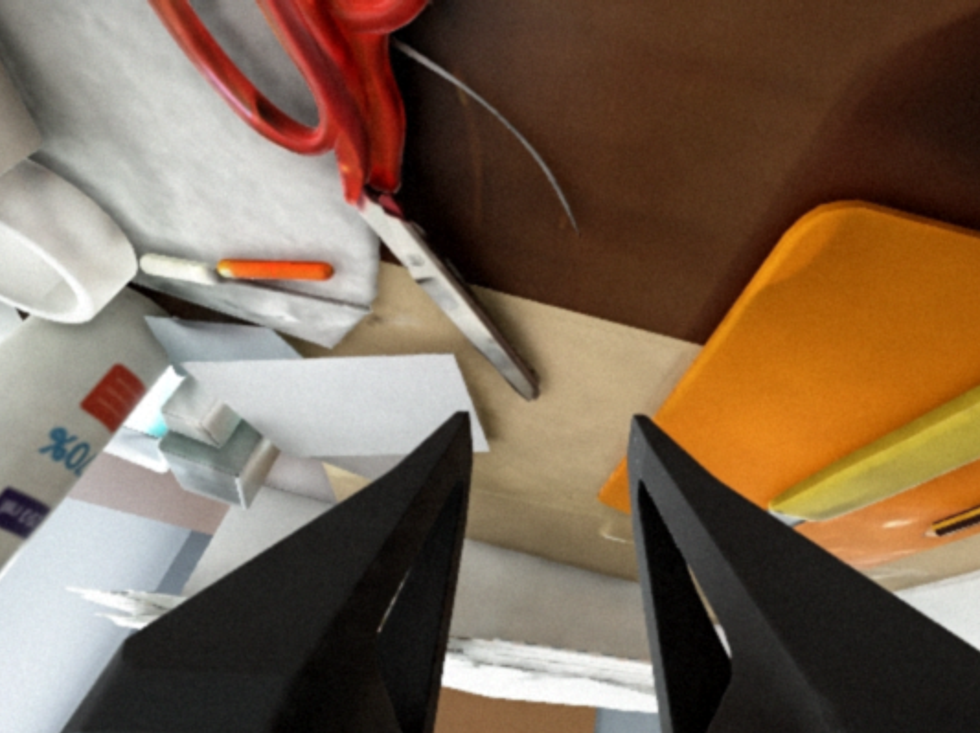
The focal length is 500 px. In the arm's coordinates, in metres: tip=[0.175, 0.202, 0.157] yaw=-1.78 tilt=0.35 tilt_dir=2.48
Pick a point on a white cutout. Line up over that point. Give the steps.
White cutout: pixel (499, 676)
Where the gripper would land: (585, 245)
Error right in the picture ≈ -0.026 m
Error up in the picture ≈ -0.298 m
Picture right, in the arm's axes = (cos(yaw), sin(yaw)) = (cos(-1.78), sin(-1.78)) = (-0.208, -0.978)
Picture up, in the arm's axes = (-sin(yaw), cos(yaw)) = (0.978, -0.208)
Move = error right × picture right + error up × picture up = -0.026 × (-0.208, -0.978) + (-0.298) × (0.978, -0.208) = (-0.286, 0.087) m
Target = tip + move = (0.175, 0.202) + (-0.286, 0.087) = (-0.111, 0.289) m
Distance to move = √((-0.286)² + 0.087²) = 0.299 m
Lined up to begin with (within 0.02 m)? 0.299 ≥ 0.02, so no
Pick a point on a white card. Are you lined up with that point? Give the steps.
White card: pixel (350, 405)
Where the gripper would land: (585, 245)
Error right in the picture ≈ -0.102 m
Error up in the picture ≈ -0.090 m
Picture right, in the arm's axes = (cos(yaw), sin(yaw)) = (cos(-1.78), sin(-1.78)) = (-0.208, -0.978)
Picture up, in the arm's axes = (-sin(yaw), cos(yaw)) = (0.978, -0.208)
Move = error right × picture right + error up × picture up = -0.102 × (-0.208, -0.978) + (-0.090) × (0.978, -0.208) = (-0.067, 0.118) m
Target = tip + move = (0.175, 0.202) + (-0.067, 0.118) = (0.108, 0.320) m
Distance to move = √((-0.067)² + 0.118²) = 0.136 m
Lined up (within 0.02 m)? 0.136 ≥ 0.02, so no
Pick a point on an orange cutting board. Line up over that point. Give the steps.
Orange cutting board: pixel (945, 304)
Where the gripper would land: (585, 245)
Error right in the picture ≈ 0.105 m
Error up in the picture ≈ -0.003 m
Picture right, in the arm's axes = (cos(yaw), sin(yaw)) = (cos(-1.78), sin(-1.78)) = (-0.208, -0.978)
Picture up, in the arm's axes = (-sin(yaw), cos(yaw)) = (0.978, -0.208)
Move = error right × picture right + error up × picture up = 0.105 × (-0.208, -0.978) + (-0.003) × (0.978, -0.208) = (-0.025, -0.102) m
Target = tip + move = (0.175, 0.202) + (-0.025, -0.102) = (0.150, 0.100) m
Distance to move = √((-0.025)² + (-0.102)²) = 0.105 m
Lined up to begin with (within 0.02 m)? 0.105 ≥ 0.02, so no
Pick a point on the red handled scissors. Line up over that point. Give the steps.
Red handled scissors: pixel (366, 105)
Where the gripper would land: (585, 245)
Error right in the picture ≈ -0.058 m
Error up in the picture ≈ 0.046 m
Picture right, in the arm's axes = (cos(yaw), sin(yaw)) = (cos(-1.78), sin(-1.78)) = (-0.208, -0.978)
Picture up, in the arm's axes = (-sin(yaw), cos(yaw)) = (0.978, -0.208)
Move = error right × picture right + error up × picture up = -0.058 × (-0.208, -0.978) + 0.046 × (0.978, -0.208) = (0.057, 0.047) m
Target = tip + move = (0.175, 0.202) + (0.057, 0.047) = (0.232, 0.249) m
Distance to move = √(0.057² + 0.047²) = 0.074 m
Lined up to begin with (within 0.02 m)? 0.074 ≥ 0.02, so no
